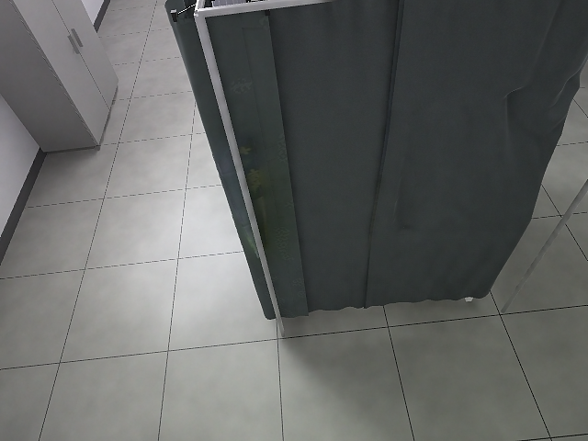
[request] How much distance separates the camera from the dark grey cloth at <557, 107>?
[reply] 1.34 meters.
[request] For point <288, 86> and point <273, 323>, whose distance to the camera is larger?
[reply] Point <273, 323>.
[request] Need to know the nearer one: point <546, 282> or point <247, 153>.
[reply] Point <247, 153>.
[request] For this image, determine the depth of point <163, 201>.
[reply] 2.99 meters.
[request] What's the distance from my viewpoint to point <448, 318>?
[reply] 2.28 meters.
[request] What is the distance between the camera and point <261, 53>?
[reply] 1.06 meters.
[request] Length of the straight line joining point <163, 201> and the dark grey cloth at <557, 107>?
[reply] 2.42 meters.
